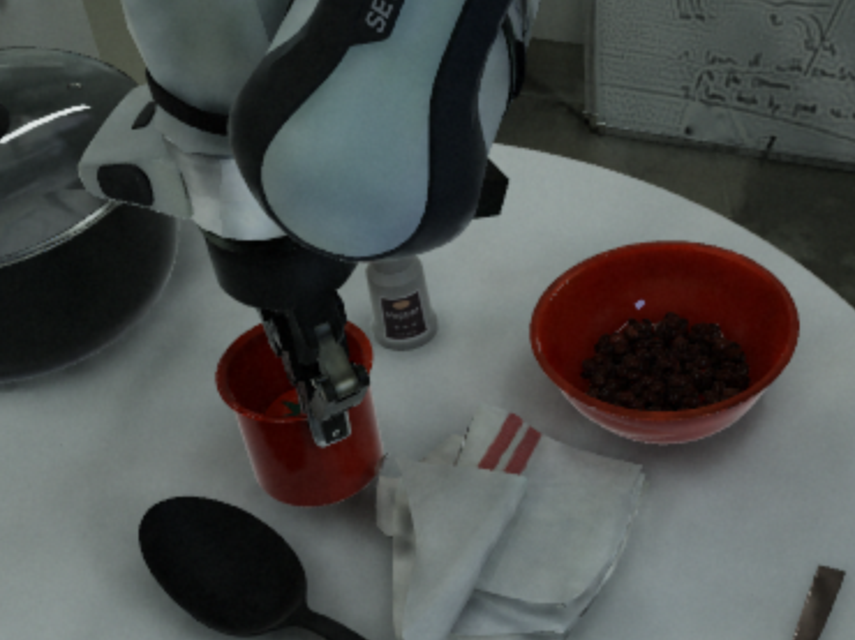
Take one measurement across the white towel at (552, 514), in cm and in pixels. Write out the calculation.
Real span ≈ 16.2 cm
Edges: (393, 561), (648, 487)
Span in pixels = sqrt((648 - 393)^2 + (561 - 487)^2) = 266 px
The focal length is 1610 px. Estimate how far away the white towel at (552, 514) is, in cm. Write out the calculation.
Depth = focal length * real span / span in pixels = 1610 * 16.2 / 266 = 98.1 cm
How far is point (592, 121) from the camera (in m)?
2.441
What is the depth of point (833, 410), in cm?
99.3
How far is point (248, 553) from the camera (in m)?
0.949
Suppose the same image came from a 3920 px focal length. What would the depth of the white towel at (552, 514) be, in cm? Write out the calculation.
Depth = focal length * real span / span in pixels = 3920 * 16.2 / 266 = 238.7 cm
